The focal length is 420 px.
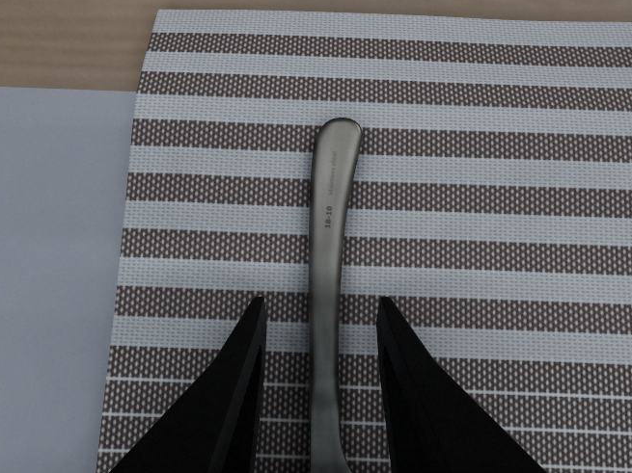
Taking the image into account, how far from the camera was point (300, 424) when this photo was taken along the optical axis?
0.155 meters

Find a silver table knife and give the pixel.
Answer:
(327, 451)

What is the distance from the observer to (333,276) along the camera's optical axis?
0.156 metres

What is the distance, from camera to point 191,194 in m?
0.166

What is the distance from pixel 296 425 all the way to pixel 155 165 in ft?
0.379

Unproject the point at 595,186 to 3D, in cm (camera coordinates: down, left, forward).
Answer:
(-2.0, -11.2, 16.7)

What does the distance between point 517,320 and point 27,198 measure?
0.657ft

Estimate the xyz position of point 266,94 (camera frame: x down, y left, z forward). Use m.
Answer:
(-0.059, 0.020, 0.172)

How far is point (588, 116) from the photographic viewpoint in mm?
172

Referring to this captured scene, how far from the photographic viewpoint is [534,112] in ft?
0.564

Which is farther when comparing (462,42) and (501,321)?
(462,42)

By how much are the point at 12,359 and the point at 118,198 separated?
0.240 feet

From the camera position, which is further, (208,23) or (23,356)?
(208,23)

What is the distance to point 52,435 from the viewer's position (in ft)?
0.512

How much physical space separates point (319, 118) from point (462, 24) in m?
0.082

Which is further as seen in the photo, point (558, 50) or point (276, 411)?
point (558, 50)

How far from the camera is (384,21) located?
0.616ft

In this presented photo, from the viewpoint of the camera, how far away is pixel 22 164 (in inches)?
6.68
